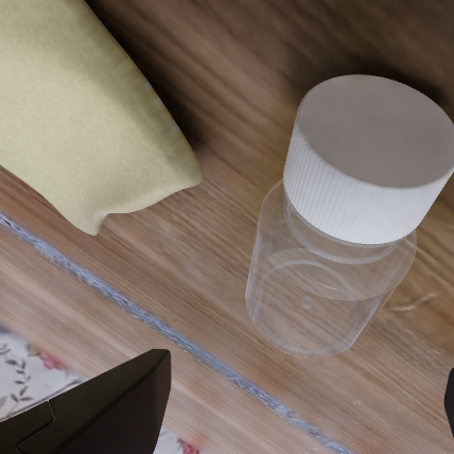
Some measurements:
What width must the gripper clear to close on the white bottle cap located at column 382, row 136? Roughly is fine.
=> Maybe 3 cm.
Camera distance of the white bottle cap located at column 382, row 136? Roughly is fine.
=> The white bottle cap located at column 382, row 136 sits about 10 cm away.
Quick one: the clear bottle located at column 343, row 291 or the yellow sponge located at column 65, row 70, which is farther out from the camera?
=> My answer is the yellow sponge.
